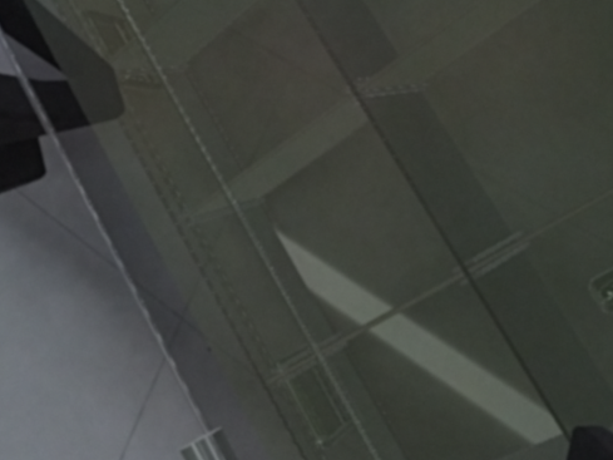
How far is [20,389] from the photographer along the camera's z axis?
0.351 m

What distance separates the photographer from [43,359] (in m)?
0.342

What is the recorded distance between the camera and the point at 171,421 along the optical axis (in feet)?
1.042

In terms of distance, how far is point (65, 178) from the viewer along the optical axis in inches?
12.72

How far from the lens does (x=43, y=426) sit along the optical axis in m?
0.348

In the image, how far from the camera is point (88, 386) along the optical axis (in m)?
0.333

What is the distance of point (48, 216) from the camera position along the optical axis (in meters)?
0.330

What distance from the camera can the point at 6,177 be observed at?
0.234 m
